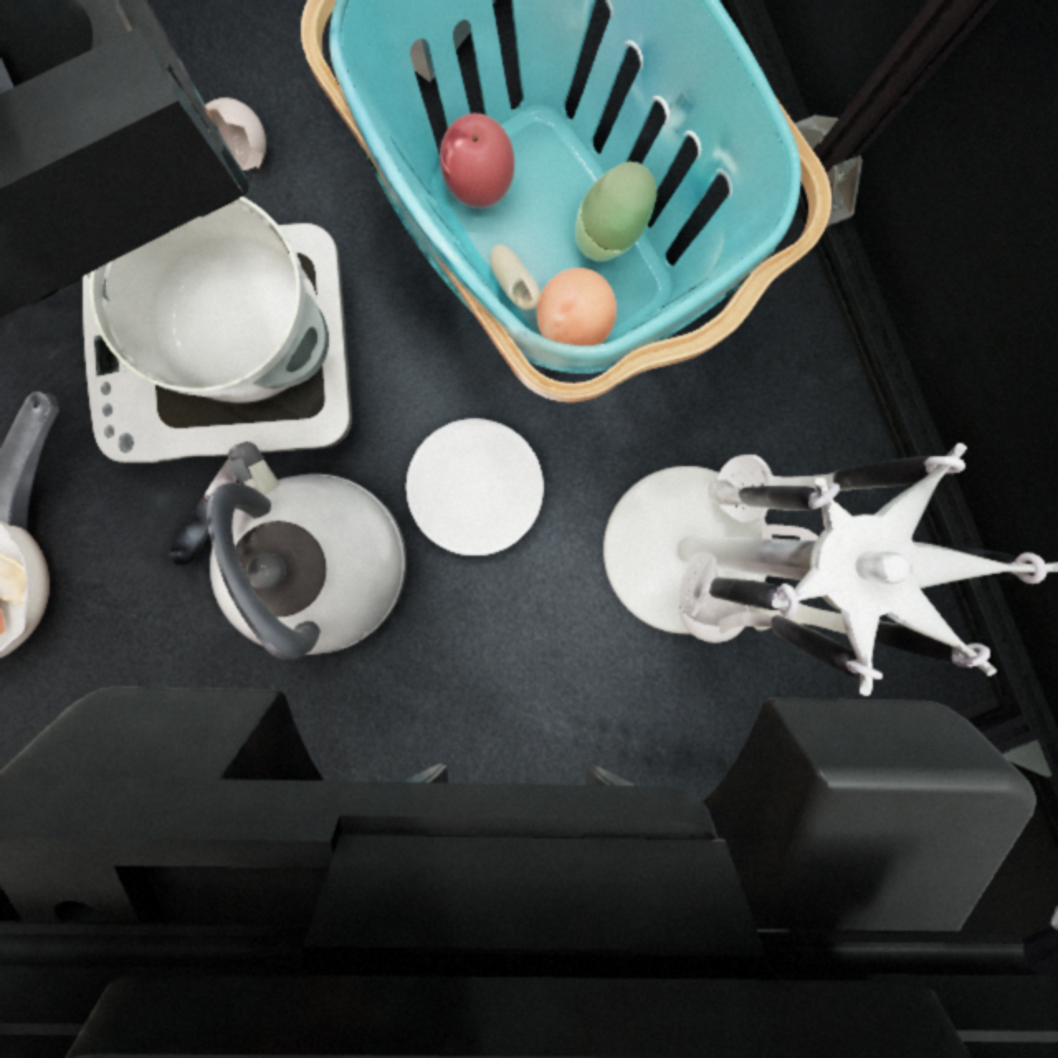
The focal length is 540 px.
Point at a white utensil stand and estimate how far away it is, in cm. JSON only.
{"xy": [893, 566], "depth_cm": 17.6}
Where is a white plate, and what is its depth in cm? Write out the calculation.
Pixel: (485, 513)
Endpoints: (426, 439), (523, 535)
Size in pixels = sqrt((523 - 426)^2 + (535 - 439)^2) = 136 px
Physical size ≈ 9.8 cm
Distance from the camera = focal length * physical size / size in pixels = 540 * 9.8 / 136 = 38.9 cm
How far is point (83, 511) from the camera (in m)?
0.389
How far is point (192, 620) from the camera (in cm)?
38.9
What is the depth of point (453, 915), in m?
0.035
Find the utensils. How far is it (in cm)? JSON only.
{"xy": [792, 496], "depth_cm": 20.8}
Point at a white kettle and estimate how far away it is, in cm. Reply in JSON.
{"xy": [336, 524], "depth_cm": 33.2}
